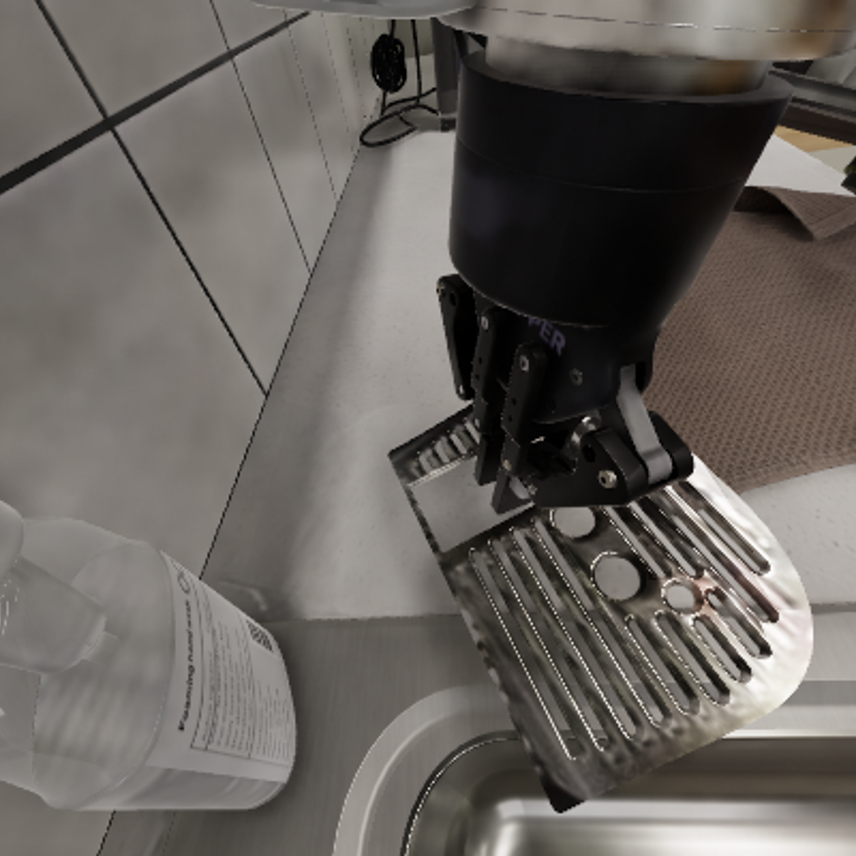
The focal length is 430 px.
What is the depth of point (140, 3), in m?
0.254
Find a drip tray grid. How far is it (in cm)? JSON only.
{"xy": [581, 771], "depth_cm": 14.8}
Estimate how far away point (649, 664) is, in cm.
16.1
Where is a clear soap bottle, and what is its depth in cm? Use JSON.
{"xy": [131, 683], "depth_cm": 11.4}
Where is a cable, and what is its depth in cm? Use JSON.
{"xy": [384, 65], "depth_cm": 77.6}
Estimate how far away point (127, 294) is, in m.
0.227
